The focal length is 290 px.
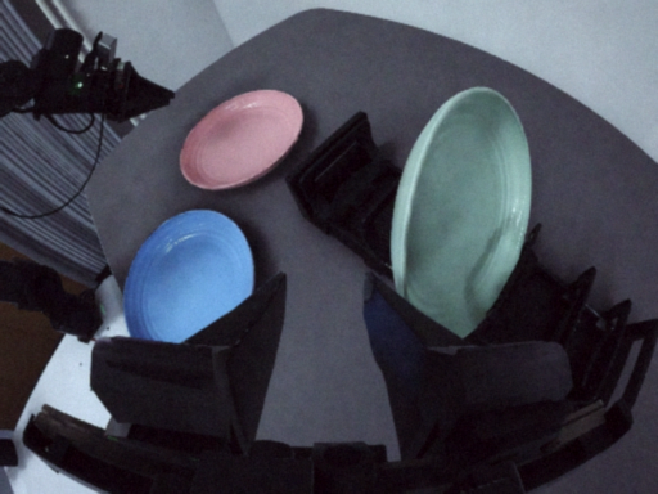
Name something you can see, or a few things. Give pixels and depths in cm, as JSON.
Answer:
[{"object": "pink plate", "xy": [275, 117], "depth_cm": 42.0}]

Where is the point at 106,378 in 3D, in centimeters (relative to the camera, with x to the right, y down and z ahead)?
(-4.3, 2.5, 4.0)

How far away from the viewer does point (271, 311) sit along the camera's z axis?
0.303 feet

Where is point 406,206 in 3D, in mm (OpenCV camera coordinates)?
(39, -20, 141)

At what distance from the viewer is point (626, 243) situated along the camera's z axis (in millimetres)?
246

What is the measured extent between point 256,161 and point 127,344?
37.4 centimetres

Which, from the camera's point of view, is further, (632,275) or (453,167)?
(632,275)

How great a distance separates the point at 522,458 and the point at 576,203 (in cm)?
38.6

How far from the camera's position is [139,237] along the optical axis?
386mm

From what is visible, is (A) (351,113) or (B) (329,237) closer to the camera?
(B) (329,237)

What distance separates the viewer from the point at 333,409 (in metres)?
0.252

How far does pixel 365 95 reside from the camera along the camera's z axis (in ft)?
1.360

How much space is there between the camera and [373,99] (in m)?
0.408

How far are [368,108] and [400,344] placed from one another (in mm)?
397

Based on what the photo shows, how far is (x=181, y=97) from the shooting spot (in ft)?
1.741

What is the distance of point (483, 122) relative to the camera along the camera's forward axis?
198 millimetres

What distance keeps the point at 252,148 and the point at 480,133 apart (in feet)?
1.020

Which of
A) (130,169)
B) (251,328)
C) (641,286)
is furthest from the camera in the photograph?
(130,169)
